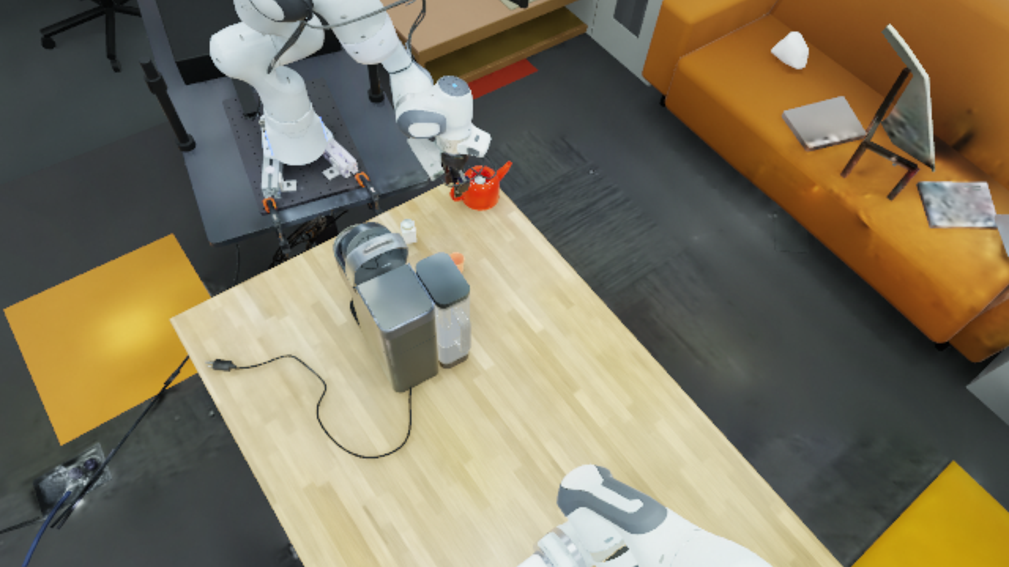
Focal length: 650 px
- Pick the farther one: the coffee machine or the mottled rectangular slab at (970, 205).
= mottled rectangular slab
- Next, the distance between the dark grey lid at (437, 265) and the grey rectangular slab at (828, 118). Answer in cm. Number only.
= 191
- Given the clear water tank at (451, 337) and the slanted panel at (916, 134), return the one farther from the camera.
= slanted panel
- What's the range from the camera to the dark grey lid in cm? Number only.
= 135
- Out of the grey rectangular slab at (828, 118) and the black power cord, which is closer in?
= black power cord
